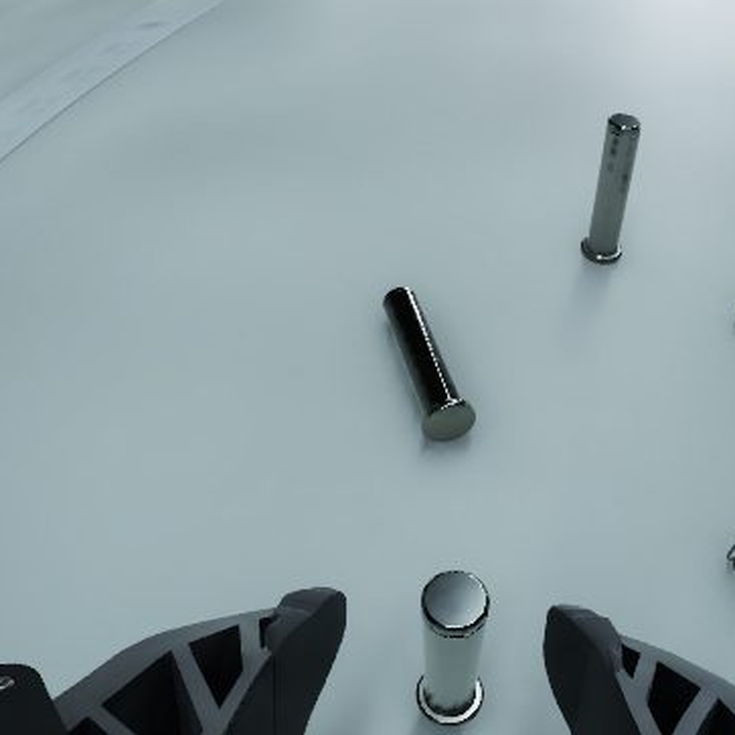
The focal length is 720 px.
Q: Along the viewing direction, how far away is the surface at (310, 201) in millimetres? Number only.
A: 300
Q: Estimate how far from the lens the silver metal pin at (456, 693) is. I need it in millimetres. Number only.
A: 139
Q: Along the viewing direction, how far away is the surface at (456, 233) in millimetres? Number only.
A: 278
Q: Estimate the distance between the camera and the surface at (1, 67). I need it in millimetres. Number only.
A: 479
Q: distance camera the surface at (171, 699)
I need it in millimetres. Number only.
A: 81
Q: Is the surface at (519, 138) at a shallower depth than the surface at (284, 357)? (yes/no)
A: no
